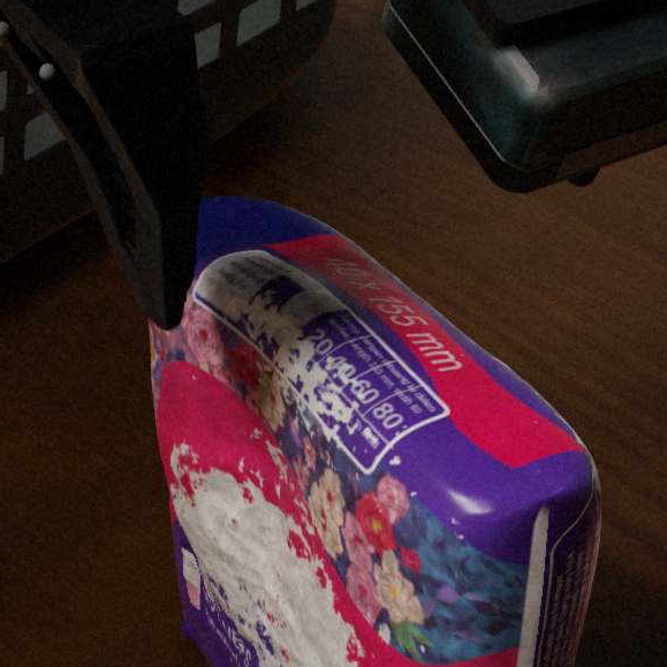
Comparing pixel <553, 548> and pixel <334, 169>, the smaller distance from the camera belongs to pixel <553, 548>.
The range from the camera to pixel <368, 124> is 0.809 meters.
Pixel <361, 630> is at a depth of 0.442 meters.
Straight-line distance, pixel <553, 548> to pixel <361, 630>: 0.047 meters.
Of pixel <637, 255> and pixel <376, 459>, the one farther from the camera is pixel <637, 255>.
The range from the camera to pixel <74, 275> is 0.709 meters.
